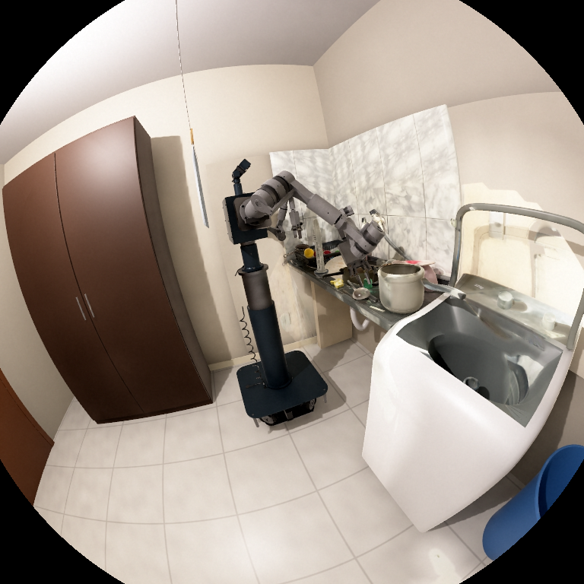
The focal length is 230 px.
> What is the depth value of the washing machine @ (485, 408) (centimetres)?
37.8 centimeters
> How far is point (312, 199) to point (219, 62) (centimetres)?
167.0 centimeters
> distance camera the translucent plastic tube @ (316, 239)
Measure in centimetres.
134.6 centimeters
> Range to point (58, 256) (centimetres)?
91.4 centimeters
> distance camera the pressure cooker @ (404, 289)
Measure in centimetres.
81.6 centimeters
